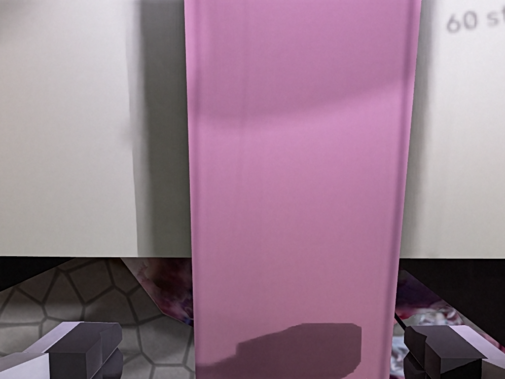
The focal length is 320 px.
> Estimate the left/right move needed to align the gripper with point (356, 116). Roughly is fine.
right: 0.03 metres
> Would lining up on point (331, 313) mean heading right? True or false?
true
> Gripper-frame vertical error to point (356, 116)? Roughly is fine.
up: 0.06 metres
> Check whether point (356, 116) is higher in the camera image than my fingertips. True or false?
true
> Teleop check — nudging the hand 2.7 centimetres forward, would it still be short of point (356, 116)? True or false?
false
